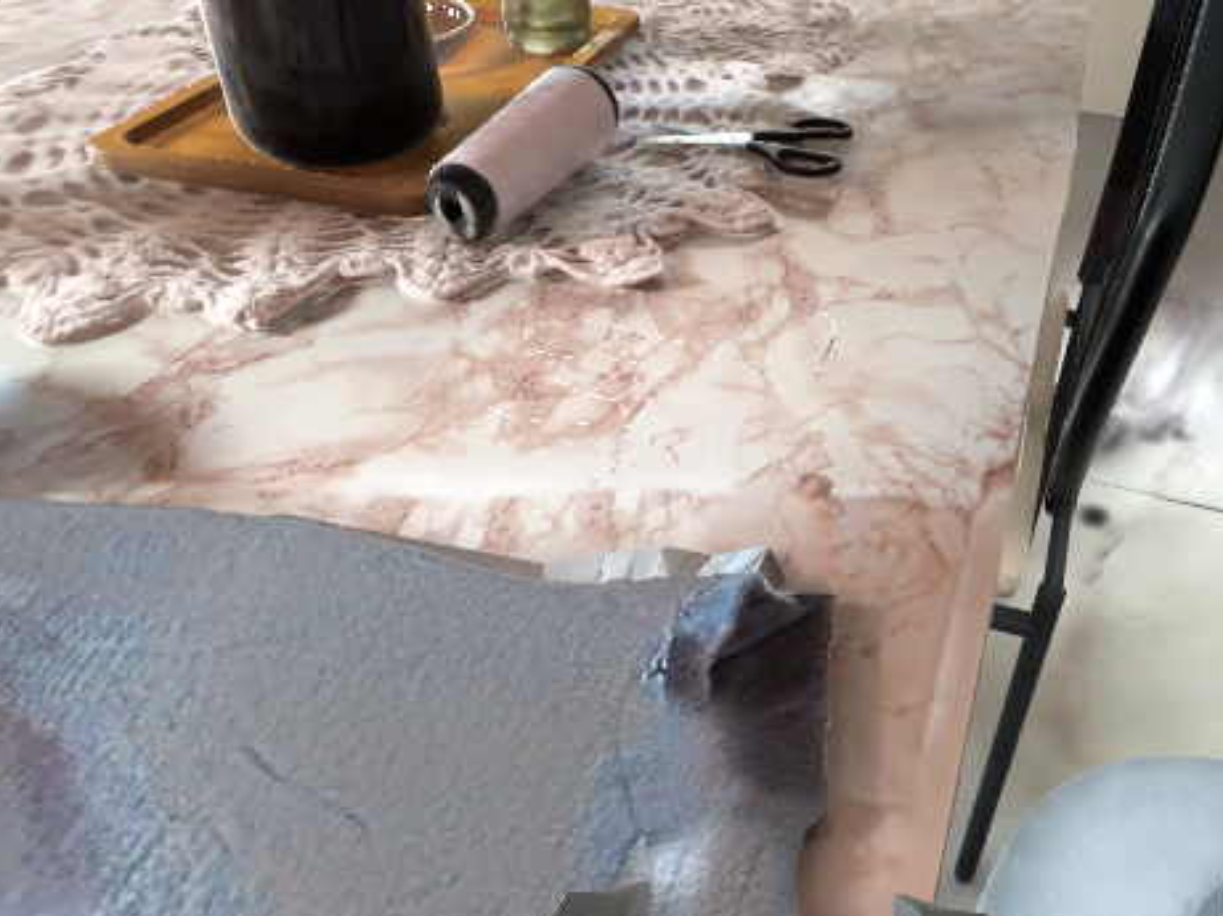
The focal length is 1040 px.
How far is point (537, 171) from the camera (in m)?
0.527
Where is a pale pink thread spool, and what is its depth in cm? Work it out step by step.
Position in the image: (521, 131)
Endpoints: (494, 114), (552, 187)
Apparent size = √((552 - 494)² + (187 - 114)²) = 93 px
Physical size ≈ 4.5 cm
Depth = focal length × physical size / apparent size = 1040 × 4.5 / 93 = 50.3 cm
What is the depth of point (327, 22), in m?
0.510
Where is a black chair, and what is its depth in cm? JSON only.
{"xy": [1118, 309], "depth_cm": 66.4}
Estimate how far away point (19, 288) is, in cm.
47.6
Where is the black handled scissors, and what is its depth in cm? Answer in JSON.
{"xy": [770, 147], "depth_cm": 60.9}
